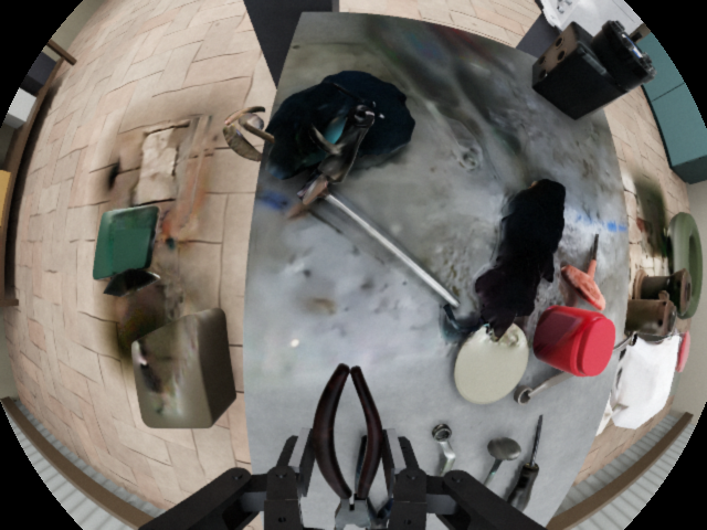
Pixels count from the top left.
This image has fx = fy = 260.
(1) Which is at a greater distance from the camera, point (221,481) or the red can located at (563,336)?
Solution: The red can located at (563,336)
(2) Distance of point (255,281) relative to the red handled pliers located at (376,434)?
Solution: 6.1 in
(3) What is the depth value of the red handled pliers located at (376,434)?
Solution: 4.6 in
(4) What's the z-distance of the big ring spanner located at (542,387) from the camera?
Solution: 7.9 in
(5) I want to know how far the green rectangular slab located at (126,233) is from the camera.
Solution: 18.4 in
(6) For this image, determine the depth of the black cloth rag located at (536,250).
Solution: 8.1 in
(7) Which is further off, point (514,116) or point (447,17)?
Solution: Point (447,17)
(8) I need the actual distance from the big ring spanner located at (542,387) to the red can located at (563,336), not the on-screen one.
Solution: 2.7 in
